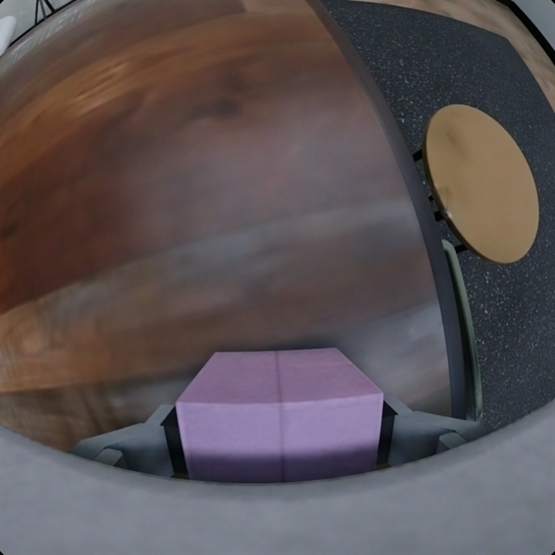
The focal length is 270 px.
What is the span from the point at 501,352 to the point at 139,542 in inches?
50.32

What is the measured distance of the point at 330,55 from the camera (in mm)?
115

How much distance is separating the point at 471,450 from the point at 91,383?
0.15 meters

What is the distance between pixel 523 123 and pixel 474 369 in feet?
5.67

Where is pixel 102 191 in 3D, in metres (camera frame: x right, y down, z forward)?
(-0.087, -0.043, 0.109)

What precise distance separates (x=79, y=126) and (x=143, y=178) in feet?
0.22

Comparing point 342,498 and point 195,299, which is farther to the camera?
point 195,299

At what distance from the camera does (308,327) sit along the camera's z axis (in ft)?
0.36

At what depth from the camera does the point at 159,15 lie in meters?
0.11

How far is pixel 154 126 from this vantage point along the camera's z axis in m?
0.11

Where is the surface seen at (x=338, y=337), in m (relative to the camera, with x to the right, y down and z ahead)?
(0.026, 0.026, 0.111)

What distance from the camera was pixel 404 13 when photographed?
86.0 centimetres

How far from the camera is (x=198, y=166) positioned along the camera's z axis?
0.363 feet

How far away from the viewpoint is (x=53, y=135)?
4.26 inches

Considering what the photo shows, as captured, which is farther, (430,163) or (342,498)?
(430,163)

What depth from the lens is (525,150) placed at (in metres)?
0.86
